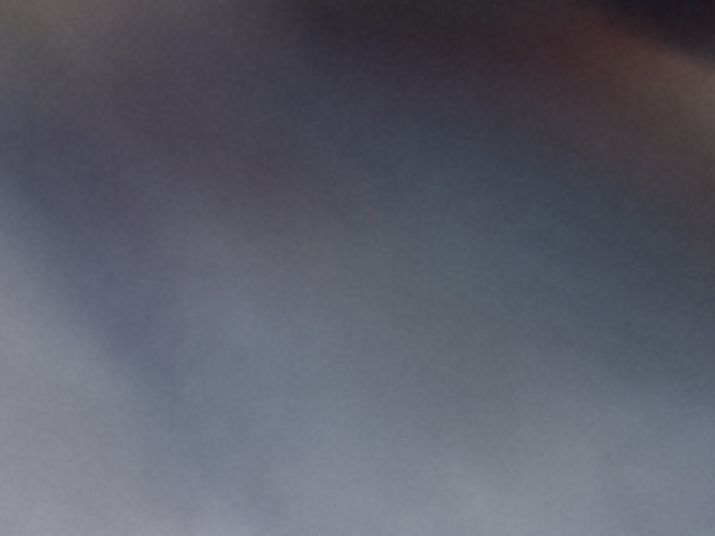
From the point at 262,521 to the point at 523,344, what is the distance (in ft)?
0.041

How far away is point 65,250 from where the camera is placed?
0.169ft

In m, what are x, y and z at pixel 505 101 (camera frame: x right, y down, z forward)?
(0.004, -0.005, 0.045)

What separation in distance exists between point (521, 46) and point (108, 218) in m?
0.014

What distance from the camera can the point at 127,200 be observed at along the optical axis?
0.161 ft

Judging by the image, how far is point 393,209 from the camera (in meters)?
0.047

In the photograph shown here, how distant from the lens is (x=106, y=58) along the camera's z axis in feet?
0.152

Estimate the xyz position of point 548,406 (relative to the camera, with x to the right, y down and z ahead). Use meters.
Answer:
(0.006, 0.004, 0.051)

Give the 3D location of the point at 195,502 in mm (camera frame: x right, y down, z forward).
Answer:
(-6, 8, 57)

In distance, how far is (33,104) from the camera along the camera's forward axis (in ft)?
0.158

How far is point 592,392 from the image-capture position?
0.166ft

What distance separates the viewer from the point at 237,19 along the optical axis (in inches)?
1.75

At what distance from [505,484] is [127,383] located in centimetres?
1.3

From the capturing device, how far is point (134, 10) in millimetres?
45

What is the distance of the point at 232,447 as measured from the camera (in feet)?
0.180
